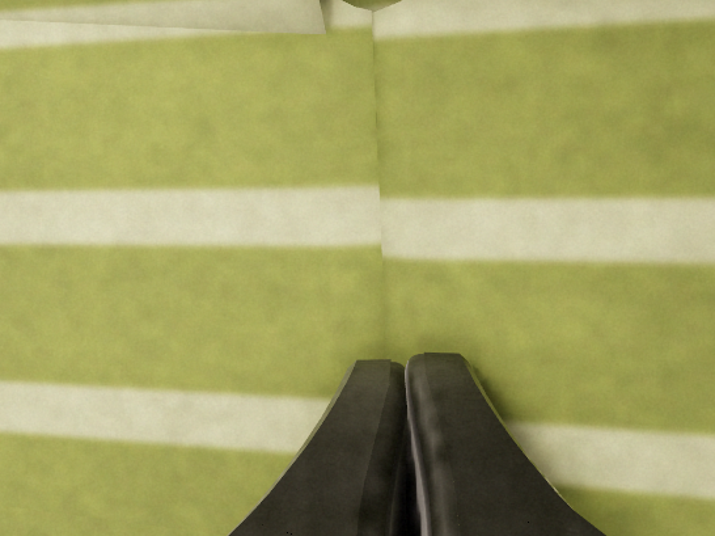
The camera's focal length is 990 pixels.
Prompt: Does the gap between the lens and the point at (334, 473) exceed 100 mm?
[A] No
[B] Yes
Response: [A] No

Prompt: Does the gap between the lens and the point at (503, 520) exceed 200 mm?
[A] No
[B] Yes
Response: [A] No

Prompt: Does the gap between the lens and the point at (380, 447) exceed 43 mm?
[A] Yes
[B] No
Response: [A] Yes

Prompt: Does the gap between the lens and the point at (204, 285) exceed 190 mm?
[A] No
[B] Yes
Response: [A] No

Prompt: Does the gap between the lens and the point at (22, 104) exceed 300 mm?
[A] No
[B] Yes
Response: [A] No

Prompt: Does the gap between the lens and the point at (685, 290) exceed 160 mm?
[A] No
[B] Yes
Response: [A] No

